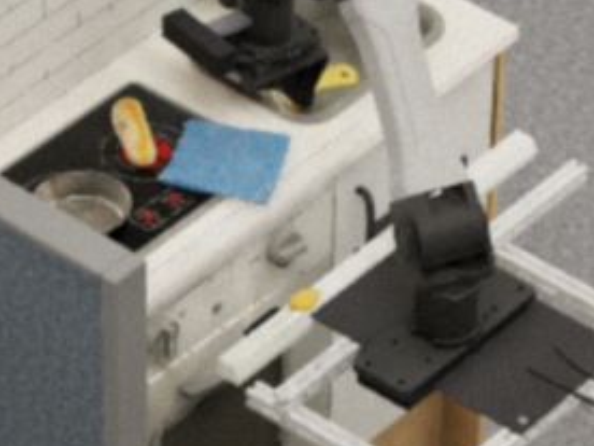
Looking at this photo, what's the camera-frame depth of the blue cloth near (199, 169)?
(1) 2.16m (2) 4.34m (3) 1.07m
(2) 4.34m
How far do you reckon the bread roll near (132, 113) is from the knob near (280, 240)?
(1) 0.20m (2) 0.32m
(1) 0.20m
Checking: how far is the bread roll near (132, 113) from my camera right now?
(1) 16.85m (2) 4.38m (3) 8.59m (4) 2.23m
(2) 4.38m
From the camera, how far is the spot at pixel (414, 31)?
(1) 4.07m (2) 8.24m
(1) 4.07m
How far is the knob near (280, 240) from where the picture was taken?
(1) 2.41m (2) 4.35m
(2) 4.35m
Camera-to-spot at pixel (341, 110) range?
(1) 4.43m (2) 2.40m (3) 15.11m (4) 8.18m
(1) 4.43m
